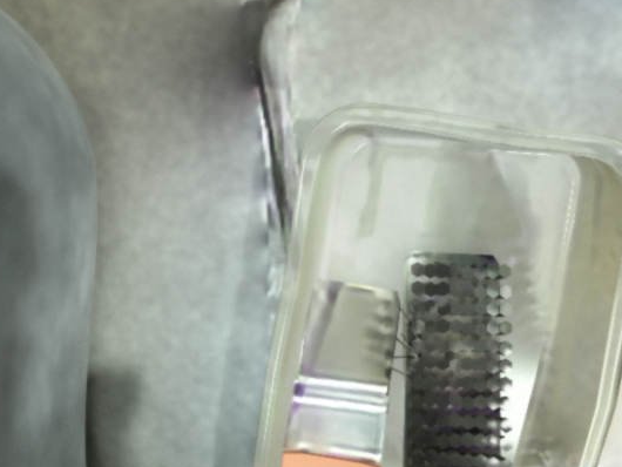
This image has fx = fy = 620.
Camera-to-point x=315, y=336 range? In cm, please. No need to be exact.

24

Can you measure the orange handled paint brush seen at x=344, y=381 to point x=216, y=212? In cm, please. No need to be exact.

8

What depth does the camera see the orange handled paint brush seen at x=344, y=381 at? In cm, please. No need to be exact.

23

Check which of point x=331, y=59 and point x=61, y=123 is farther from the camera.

point x=331, y=59

